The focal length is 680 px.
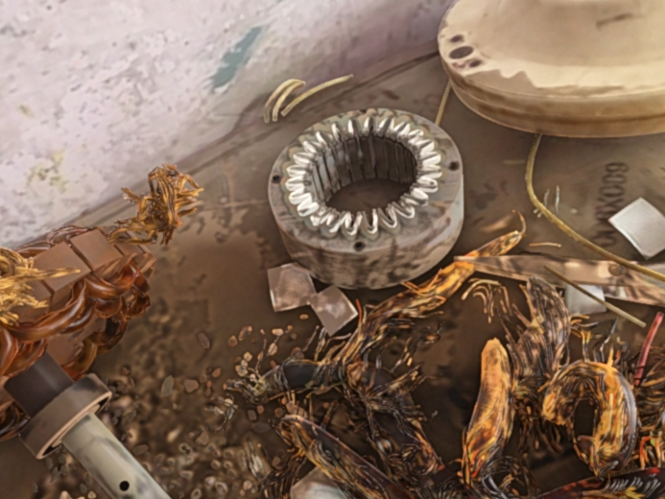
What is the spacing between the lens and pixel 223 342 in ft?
1.04

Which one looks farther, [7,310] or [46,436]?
[46,436]

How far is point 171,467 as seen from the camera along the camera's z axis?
11.18 inches

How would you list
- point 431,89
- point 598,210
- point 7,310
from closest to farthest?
point 7,310, point 598,210, point 431,89

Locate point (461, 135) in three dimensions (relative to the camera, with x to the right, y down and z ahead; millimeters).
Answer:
(70, -62, 371)

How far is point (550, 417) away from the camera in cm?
25.1

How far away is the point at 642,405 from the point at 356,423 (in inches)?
4.20

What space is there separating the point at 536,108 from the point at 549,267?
70 mm

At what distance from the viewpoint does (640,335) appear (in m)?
0.29

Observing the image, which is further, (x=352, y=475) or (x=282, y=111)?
(x=282, y=111)

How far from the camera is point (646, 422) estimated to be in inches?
9.93

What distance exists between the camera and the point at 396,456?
0.26 meters

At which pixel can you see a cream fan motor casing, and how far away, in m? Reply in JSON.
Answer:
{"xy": [654, 57], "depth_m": 0.286}

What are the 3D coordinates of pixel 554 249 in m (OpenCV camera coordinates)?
(0.103, 0.000, 0.319)

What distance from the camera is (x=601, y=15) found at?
0.30 m

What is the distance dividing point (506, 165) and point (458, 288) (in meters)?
0.08

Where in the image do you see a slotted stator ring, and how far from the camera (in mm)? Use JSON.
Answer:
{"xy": [408, 235], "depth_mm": 297}

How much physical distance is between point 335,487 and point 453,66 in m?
0.21

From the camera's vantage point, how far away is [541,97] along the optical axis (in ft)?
0.97
